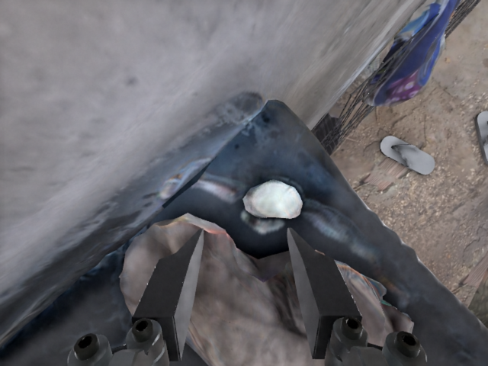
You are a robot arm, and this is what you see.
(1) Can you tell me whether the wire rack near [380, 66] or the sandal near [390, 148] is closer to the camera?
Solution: wire rack
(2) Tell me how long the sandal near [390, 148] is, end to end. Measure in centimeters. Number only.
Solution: 24.5
